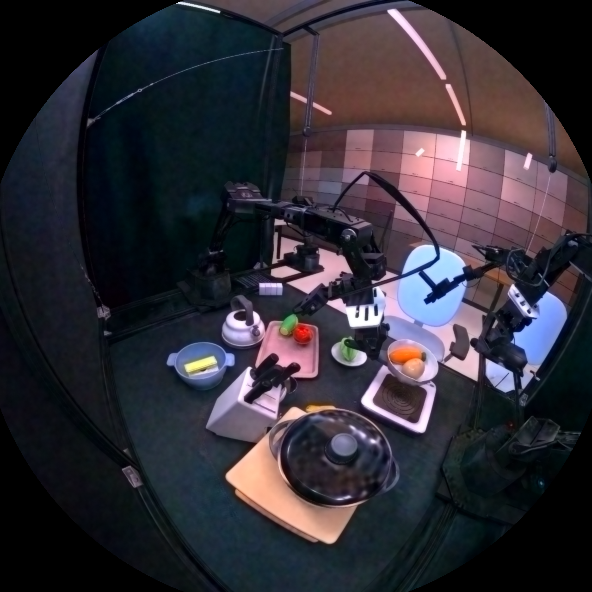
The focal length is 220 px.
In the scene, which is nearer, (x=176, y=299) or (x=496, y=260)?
(x=496, y=260)

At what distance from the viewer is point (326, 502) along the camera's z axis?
0.13 m

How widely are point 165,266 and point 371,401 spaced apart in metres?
0.83

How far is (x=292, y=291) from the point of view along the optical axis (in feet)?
2.93

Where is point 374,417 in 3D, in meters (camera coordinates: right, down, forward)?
(0.160, 0.249, 0.379)

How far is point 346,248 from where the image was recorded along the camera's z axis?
30.5 centimetres

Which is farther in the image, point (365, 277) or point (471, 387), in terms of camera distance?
point (471, 387)

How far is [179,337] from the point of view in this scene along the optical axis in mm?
560

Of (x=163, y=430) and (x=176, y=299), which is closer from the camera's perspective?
(x=163, y=430)

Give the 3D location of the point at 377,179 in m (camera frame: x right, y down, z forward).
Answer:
(0.123, -0.176, 0.281)

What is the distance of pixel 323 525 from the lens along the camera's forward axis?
13.9 centimetres

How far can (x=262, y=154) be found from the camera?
84.0 centimetres

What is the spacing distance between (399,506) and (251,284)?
0.89 metres

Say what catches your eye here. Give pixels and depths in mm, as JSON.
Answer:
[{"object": "pot lid", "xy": [346, 472], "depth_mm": 152}, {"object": "blue pot", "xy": [227, 360], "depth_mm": 440}, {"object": "knife block", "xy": [246, 417], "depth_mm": 282}, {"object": "kettle", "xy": [238, 328], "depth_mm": 540}]

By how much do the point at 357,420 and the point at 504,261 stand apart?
0.31 meters

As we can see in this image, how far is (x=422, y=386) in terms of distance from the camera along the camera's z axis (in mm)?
424

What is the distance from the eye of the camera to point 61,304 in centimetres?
21.8

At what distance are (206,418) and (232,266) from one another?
2.498 feet
